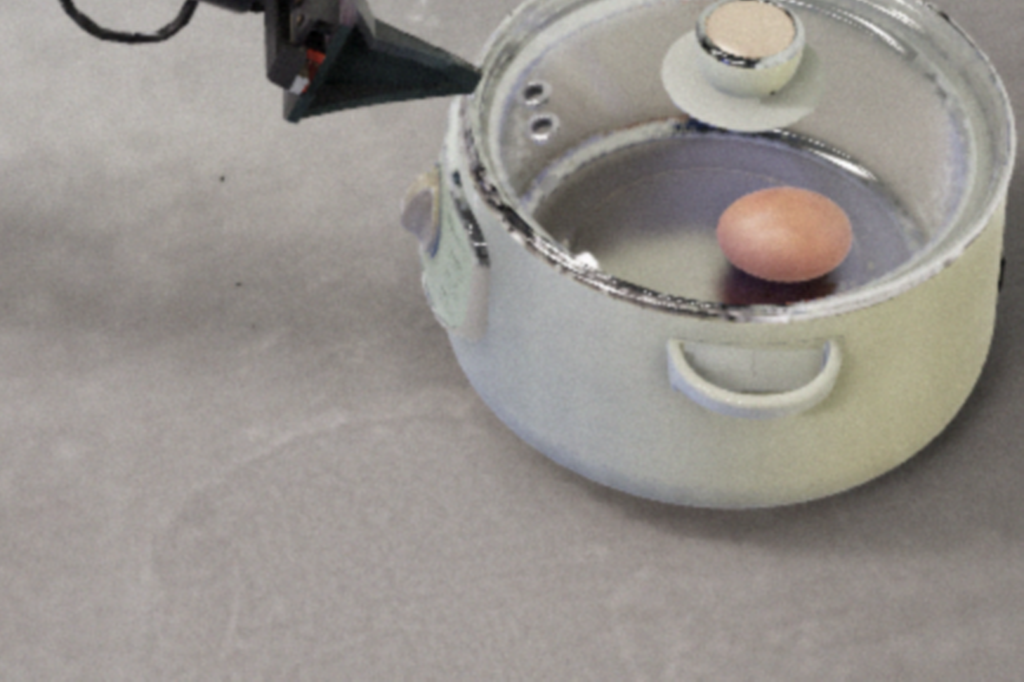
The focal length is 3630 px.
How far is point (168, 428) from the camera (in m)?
1.646
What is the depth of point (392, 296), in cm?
170.4
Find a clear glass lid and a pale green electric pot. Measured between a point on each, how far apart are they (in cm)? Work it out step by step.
Clear glass lid: at (633, 100), depth ≈ 156.2 cm
Pale green electric pot: at (659, 366), depth ≈ 152.7 cm
Difference in the image plane ≈ 11.4 cm
Depth difference = 156.2 − 152.7 = 3.5 cm
Distance = √(difference in the image plane² + depth difference²) = √(11.4² + 3.5²) = 11.9 cm
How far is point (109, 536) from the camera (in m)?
1.600
